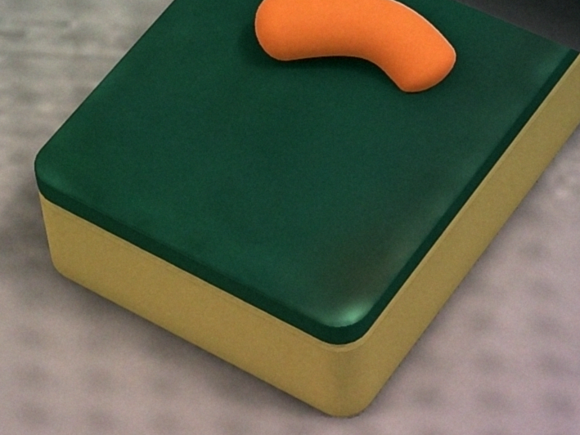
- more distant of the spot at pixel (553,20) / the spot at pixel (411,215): the spot at pixel (411,215)
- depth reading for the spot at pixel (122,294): 45.1 cm
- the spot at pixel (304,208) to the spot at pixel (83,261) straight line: 4.4 cm
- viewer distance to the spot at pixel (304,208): 43.2 cm
